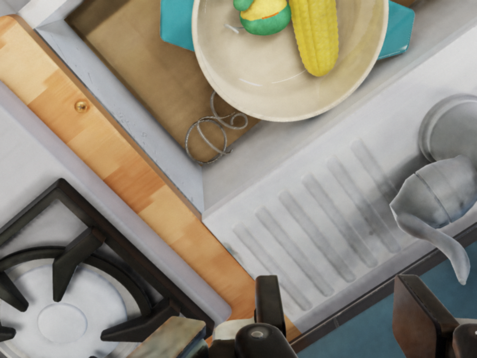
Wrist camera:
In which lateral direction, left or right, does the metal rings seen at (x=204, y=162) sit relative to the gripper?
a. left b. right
a
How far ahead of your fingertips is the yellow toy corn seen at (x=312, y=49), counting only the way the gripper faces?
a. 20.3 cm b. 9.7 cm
a
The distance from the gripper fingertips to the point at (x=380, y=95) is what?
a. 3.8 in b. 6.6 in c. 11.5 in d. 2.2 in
b
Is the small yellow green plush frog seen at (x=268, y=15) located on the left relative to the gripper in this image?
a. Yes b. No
a
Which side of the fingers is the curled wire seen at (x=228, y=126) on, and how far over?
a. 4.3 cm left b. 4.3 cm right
a
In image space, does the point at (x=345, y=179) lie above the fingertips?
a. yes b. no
a
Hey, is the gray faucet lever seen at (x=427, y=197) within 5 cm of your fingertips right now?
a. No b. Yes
a
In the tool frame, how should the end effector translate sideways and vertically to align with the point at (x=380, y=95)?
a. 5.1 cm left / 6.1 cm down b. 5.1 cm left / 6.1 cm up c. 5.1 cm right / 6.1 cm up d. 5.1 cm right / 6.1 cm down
c
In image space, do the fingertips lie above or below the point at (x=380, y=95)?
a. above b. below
b
